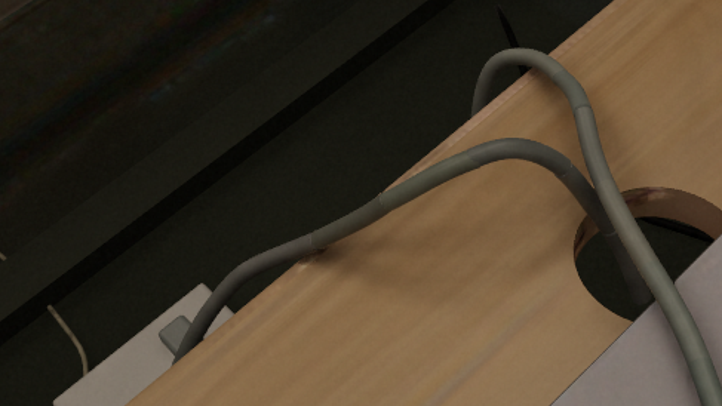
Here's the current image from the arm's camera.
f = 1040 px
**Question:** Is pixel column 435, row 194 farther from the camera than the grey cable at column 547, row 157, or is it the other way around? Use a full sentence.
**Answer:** Comparing pixel column 435, row 194 with the grey cable at column 547, row 157, the object at greater depth is pixel column 435, row 194.

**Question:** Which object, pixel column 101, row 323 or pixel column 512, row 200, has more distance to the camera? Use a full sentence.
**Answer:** From the camera's viewpoint, the farther of pixel column 101, row 323 and pixel column 512, row 200 is pixel column 101, row 323.

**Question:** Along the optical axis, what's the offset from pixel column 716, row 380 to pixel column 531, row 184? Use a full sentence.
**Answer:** How much farther pixel column 531, row 184 is than pixel column 716, row 380 from the camera: 9.3 centimeters.

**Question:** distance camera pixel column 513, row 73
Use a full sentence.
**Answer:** The camera sees pixel column 513, row 73 at a depth of 130.1 centimeters.

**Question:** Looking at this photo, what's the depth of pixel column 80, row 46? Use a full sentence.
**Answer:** Measured from the camera, pixel column 80, row 46 is 144.6 centimeters away.

